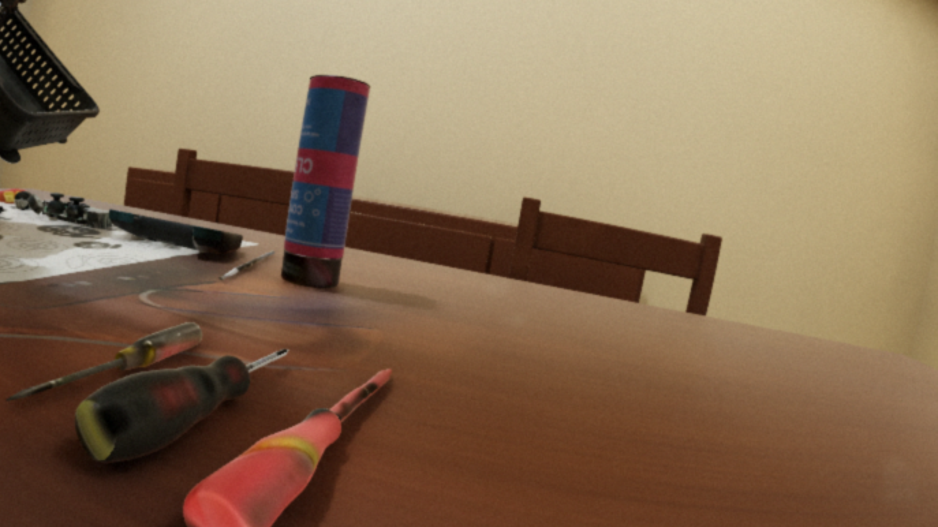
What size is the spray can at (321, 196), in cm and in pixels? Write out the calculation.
Physical size ≈ 17.6 cm
Edges: (307, 286), (340, 76)
Size in pixels = √((340 − 307)² + (286 − 76)²) = 213 px
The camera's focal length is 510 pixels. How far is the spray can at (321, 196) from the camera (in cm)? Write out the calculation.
Depth = focal length × physical size / size in pixels = 510 × 17.6 / 213 = 42.1 cm
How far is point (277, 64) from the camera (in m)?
1.996
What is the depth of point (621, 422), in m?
0.230
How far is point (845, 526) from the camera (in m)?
0.131
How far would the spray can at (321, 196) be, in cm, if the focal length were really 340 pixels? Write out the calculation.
Depth = focal length × physical size / size in pixels = 340 × 17.6 / 213 = 28.1 cm
